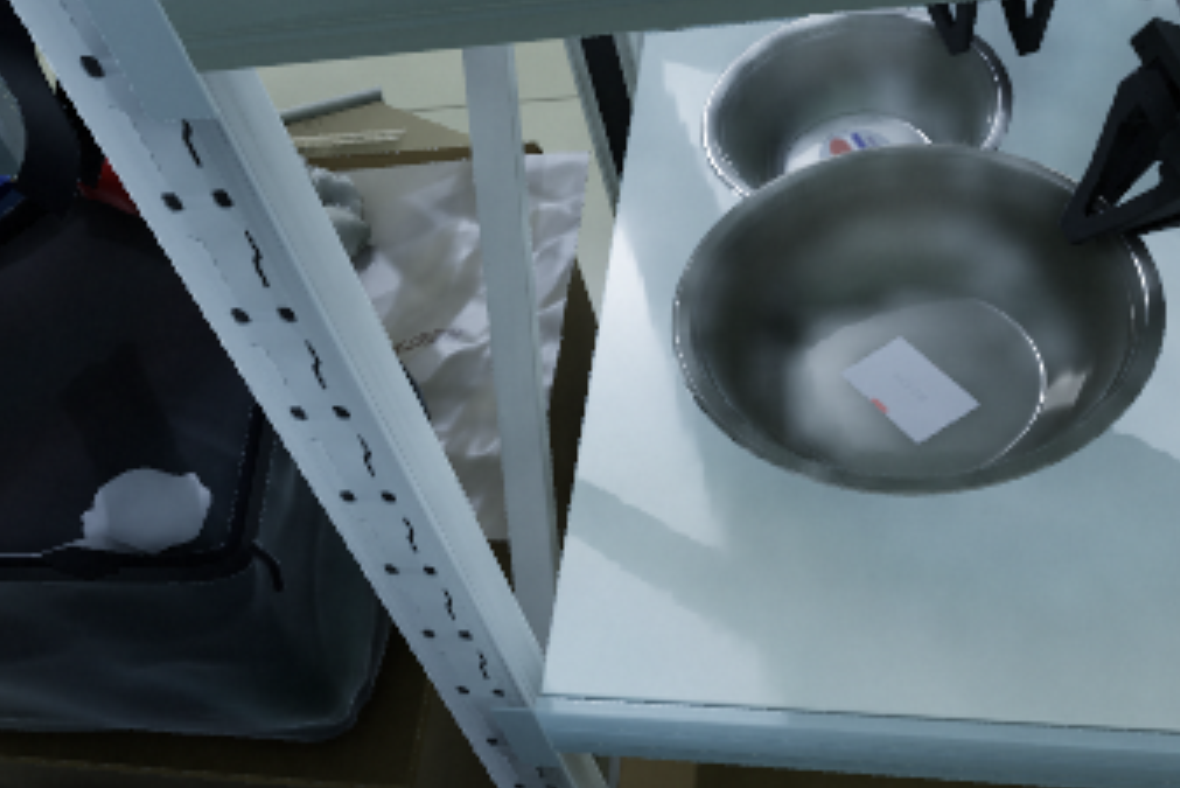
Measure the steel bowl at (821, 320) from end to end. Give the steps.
Real span ≈ 21.6 cm
Edge pixels: (672, 320), (1165, 320)
Span in the image = 1165 - 672 = 493 px
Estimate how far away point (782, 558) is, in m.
0.796
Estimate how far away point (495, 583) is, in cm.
73.0
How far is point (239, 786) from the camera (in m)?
0.933
